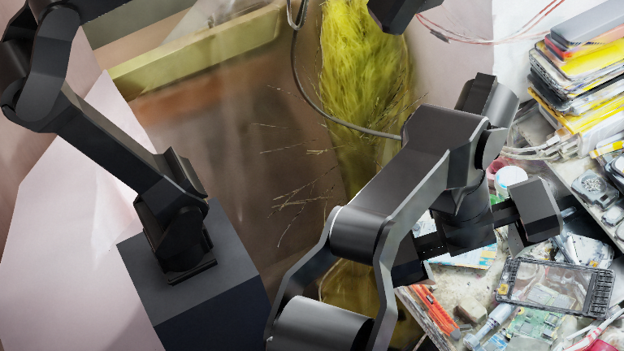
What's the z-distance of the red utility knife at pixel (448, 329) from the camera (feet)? approx. 3.9 ft
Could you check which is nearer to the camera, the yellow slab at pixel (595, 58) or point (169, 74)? the yellow slab at pixel (595, 58)
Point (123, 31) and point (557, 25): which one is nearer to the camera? point (557, 25)
